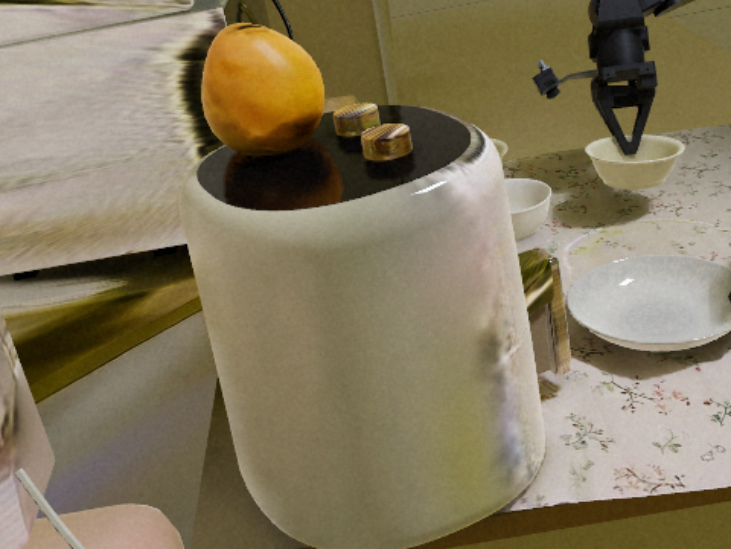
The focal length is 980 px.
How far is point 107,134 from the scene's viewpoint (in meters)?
0.980

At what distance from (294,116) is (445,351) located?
19.5cm

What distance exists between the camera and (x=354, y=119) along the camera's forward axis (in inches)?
28.09

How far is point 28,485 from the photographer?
1.554ft

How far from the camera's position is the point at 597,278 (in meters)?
0.981

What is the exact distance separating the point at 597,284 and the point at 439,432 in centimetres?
37.1

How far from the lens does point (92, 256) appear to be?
3.405ft

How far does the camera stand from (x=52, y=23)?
0.938m

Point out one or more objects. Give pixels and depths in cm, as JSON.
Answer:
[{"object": "large citrus fruit", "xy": [273, 104], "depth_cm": 67.6}, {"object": "cream bowl", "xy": [609, 163], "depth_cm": 110.9}, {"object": "large speckled plate", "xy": [670, 304], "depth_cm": 95.1}, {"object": "thin whitish rod", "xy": [51, 516], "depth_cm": 46.9}, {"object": "white air fryer", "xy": [419, 409], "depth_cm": 65.7}]

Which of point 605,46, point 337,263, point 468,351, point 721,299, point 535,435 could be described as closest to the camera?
point 337,263

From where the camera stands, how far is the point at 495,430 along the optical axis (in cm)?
69.6

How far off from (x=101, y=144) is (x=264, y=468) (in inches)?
17.03

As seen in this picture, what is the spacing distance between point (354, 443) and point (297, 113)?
23.1cm

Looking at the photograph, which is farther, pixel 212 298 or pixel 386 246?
pixel 212 298

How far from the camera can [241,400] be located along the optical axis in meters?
0.698

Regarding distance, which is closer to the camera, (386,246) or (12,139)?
(386,246)

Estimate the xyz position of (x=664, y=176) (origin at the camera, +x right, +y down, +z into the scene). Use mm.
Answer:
(343, -113, 1119)

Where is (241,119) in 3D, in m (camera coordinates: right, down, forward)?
(-0.087, -0.108, 0.683)
